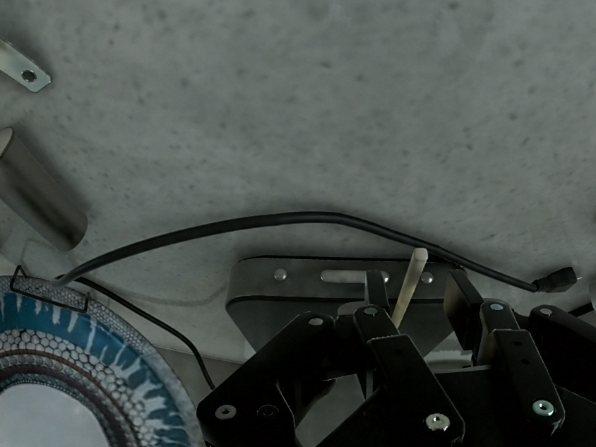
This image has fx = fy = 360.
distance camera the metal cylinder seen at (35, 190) Somewhere near 0.166 m.
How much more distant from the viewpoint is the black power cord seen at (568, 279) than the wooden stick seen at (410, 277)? It's 0.064 m farther away.
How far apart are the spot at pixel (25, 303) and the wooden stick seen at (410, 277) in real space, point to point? My estimate is 0.421 m.
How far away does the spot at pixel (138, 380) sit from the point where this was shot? Its depth is about 0.381 m.
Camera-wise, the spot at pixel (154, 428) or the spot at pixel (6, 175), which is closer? That would be the spot at pixel (6, 175).
